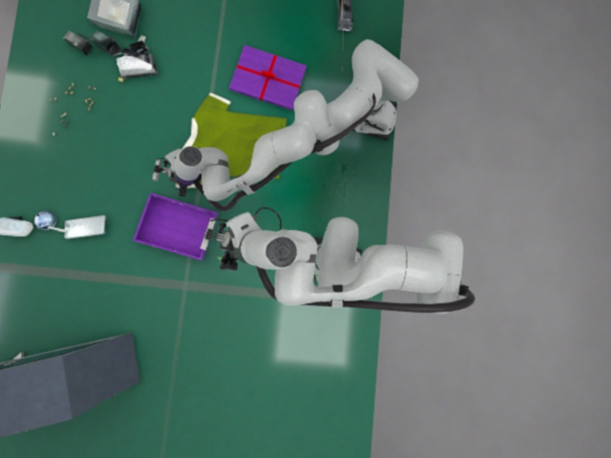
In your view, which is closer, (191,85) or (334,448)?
(334,448)

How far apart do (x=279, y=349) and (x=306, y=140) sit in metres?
0.84

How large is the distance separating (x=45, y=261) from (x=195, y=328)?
2.118ft

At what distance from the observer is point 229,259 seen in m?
1.01

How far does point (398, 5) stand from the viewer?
1.69 metres

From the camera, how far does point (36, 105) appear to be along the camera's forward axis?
149.9 cm

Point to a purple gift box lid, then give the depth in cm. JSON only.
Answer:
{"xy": [277, 78], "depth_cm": 157.5}

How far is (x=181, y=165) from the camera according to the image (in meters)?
1.18

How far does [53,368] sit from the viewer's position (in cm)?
110.5

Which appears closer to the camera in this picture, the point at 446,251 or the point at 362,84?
the point at 446,251

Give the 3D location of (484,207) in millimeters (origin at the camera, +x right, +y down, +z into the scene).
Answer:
(1216, -147, 2394)

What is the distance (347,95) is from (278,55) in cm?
65.7

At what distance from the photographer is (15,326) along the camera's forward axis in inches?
54.60

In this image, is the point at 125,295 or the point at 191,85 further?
the point at 191,85

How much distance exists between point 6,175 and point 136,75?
65.3 centimetres

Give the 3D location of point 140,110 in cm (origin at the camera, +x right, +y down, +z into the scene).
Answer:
(-69.9, -50.3, 153.0)

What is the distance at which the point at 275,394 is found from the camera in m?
1.43

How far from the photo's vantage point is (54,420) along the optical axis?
109.0 cm
